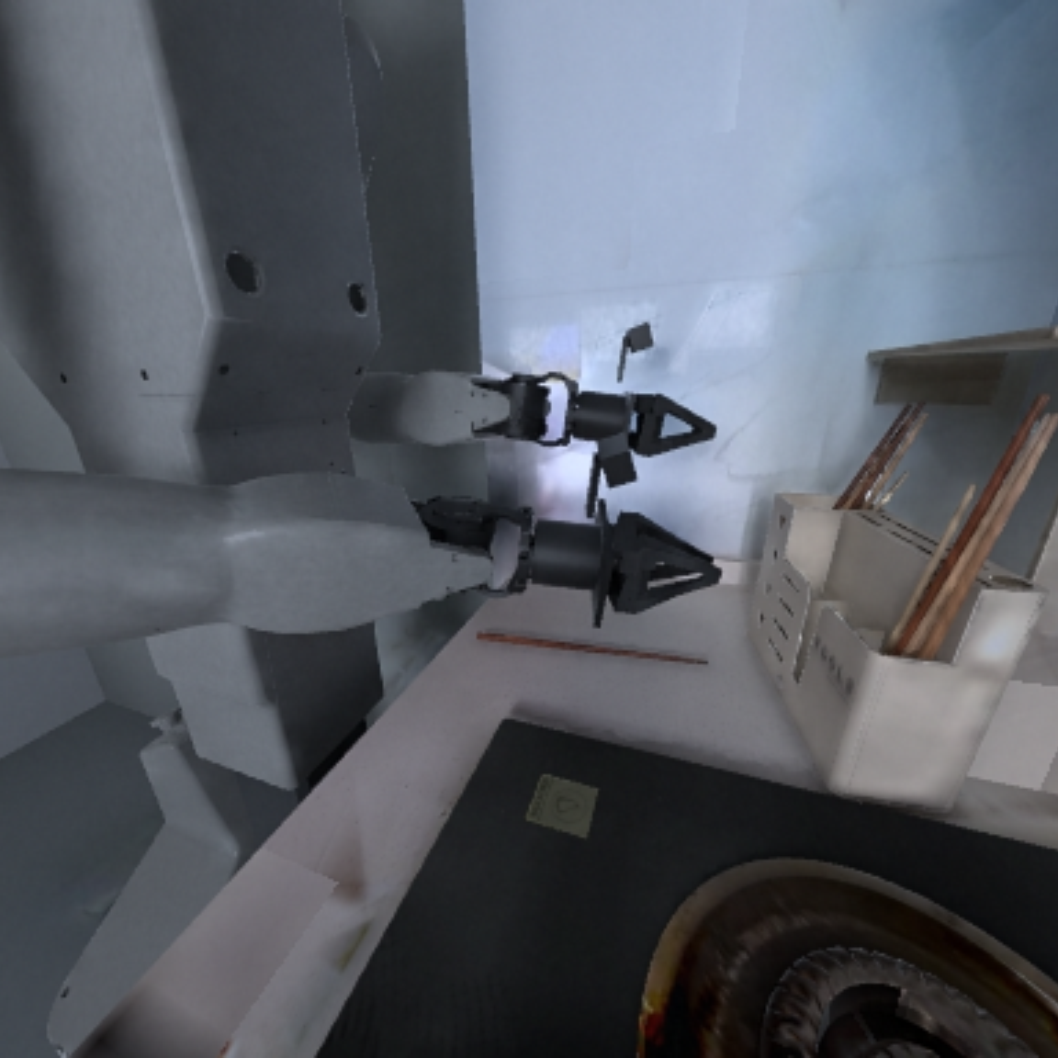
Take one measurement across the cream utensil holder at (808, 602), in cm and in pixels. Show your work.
True size ≈ 20.6 cm
Opposite edges: (812, 762), (920, 527)
Apparent size = √((920 - 812)² + (762 - 527)²) = 259 px
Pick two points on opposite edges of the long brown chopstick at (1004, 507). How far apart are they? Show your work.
True size ≈ 15.3 cm
Opposite edges: (924, 658), (1054, 413)
Apparent size = √((1054 - 924)² + (658 - 413)²) = 277 px
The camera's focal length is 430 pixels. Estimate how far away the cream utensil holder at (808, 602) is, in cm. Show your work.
Distance from the camera = focal length · true size / apparent size = 430 · 20.6 / 259 = 34.2 cm
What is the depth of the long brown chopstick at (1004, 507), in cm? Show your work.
Distance from the camera = focal length · true size / apparent size = 430 · 15.3 / 277 = 23.8 cm
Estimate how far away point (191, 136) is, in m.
0.27
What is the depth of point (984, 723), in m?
0.28
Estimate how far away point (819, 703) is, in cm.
34.3
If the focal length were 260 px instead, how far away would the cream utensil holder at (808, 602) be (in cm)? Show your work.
Distance from the camera = focal length · true size / apparent size = 260 · 20.6 / 259 = 20.7 cm
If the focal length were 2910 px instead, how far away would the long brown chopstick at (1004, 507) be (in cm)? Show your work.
Distance from the camera = focal length · true size / apparent size = 2910 · 15.3 / 277 = 160.7 cm
